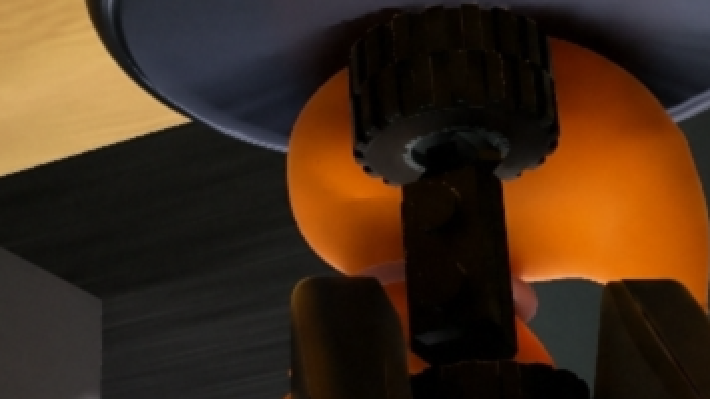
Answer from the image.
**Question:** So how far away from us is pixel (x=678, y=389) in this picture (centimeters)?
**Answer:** 14.7cm

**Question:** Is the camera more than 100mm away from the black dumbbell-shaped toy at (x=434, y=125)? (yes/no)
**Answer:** Yes

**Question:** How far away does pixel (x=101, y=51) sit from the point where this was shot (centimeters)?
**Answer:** 45.0cm

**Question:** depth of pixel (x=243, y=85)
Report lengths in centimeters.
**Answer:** 22.7cm

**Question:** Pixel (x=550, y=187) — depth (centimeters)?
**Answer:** 20.9cm

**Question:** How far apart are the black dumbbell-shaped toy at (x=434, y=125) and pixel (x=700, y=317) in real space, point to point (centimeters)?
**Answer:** 3.5cm

